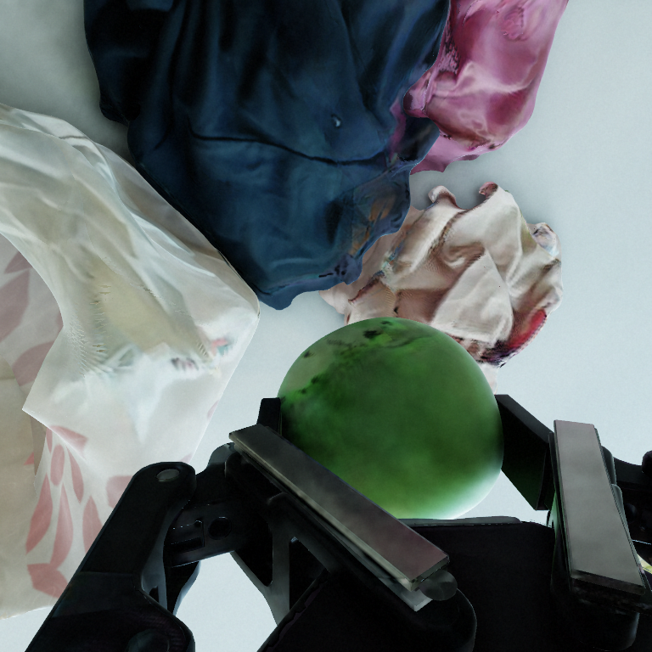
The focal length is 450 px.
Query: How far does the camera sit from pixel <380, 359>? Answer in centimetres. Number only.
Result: 13.5
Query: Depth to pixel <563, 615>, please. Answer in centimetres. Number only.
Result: 6.8
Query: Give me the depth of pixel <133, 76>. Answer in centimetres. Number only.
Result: 26.7
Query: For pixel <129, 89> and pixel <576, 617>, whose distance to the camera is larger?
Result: pixel <129, 89>
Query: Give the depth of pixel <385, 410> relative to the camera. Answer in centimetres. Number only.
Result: 12.7
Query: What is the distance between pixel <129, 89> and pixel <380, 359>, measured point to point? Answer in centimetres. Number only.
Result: 24.7
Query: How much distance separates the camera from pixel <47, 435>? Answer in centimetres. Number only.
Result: 29.8
